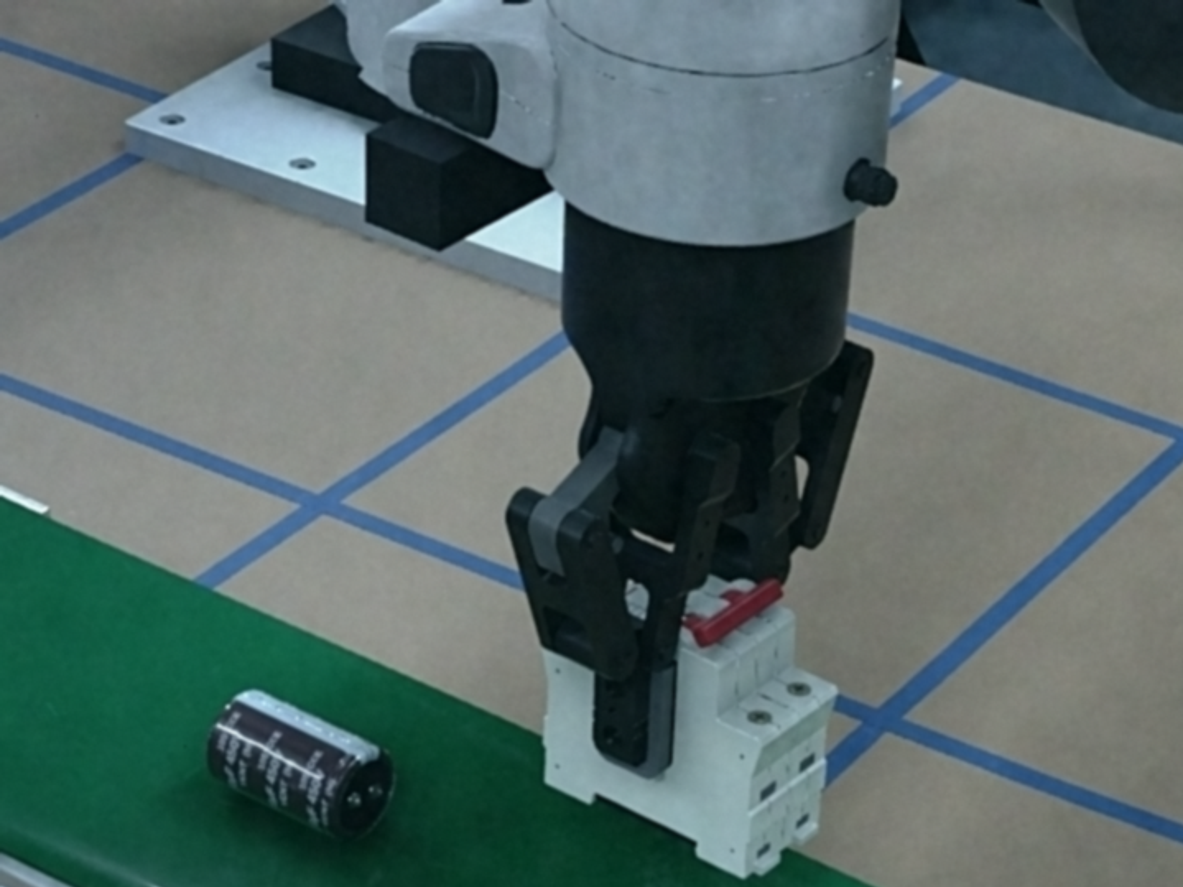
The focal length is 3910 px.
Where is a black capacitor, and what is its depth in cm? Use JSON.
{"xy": [341, 775], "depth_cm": 116.3}
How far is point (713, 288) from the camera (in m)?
0.976
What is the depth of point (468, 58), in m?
0.983
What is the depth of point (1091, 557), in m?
1.481
